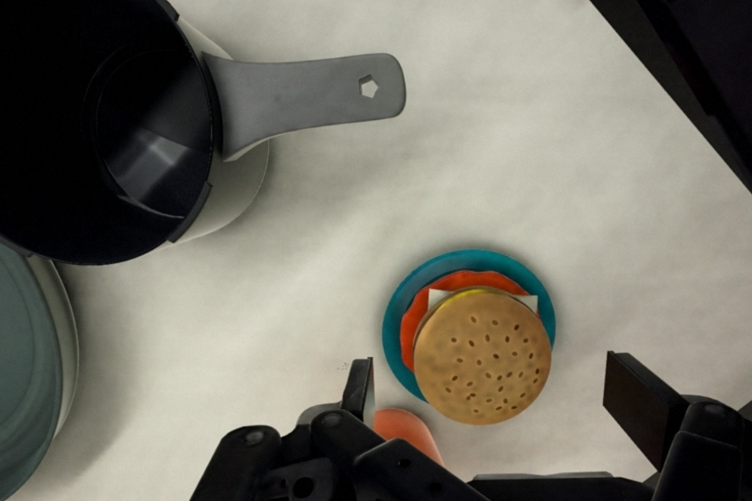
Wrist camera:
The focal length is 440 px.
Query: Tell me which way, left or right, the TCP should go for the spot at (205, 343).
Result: left
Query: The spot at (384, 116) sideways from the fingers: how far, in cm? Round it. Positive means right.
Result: -4
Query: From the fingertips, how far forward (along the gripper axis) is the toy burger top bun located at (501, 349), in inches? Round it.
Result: 1
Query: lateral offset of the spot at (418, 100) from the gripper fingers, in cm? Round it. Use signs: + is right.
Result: -2
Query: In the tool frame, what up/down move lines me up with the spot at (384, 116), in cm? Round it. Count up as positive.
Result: 9
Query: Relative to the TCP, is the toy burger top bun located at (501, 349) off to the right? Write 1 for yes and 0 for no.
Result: 1
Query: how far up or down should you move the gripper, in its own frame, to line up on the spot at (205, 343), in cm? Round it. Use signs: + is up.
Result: -3
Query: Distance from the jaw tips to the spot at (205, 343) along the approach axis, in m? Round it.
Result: 0.10
